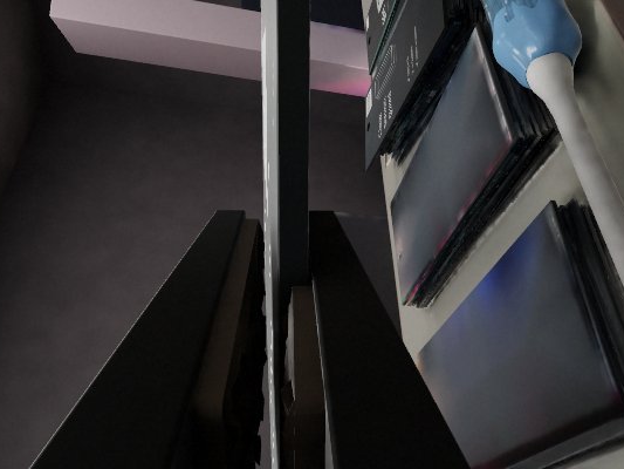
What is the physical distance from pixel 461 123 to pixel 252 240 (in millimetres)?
308

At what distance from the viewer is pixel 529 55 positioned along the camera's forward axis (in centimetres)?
26.2

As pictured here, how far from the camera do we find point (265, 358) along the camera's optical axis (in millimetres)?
82

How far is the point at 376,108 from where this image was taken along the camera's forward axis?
0.526m

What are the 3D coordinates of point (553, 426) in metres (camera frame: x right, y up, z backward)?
(0.108, -0.086, -0.242)

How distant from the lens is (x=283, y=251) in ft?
0.171

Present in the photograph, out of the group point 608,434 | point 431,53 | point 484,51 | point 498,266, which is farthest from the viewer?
point 431,53

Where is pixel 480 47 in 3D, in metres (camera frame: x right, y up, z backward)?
(0.103, 0.114, -0.331)

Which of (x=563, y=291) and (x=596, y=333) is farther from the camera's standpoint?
(x=563, y=291)

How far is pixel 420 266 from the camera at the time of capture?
0.399m

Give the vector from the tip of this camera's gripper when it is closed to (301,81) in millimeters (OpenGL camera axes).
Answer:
(4, 23, 33)

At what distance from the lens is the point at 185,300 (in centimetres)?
4.8

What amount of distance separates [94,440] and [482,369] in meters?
0.307

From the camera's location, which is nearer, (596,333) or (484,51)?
(596,333)

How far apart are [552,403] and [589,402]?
0.026 metres

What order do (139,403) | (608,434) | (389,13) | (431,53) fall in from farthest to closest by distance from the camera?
(389,13)
(431,53)
(608,434)
(139,403)

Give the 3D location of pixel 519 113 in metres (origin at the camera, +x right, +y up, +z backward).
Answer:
(0.109, 0.064, -0.286)

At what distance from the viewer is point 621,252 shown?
197 mm

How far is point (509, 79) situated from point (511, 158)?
47 mm

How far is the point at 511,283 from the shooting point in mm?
289

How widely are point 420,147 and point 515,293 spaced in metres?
0.172

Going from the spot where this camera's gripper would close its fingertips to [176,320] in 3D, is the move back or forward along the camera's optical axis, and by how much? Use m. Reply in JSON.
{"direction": "back", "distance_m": 0.037}

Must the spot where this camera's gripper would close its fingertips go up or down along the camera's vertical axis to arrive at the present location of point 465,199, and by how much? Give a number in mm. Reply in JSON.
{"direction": "up", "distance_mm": 30}

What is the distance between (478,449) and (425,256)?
13.6cm

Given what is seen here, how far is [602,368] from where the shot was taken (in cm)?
21.6

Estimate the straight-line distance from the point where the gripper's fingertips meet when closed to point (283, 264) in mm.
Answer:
29

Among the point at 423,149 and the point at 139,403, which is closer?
the point at 139,403
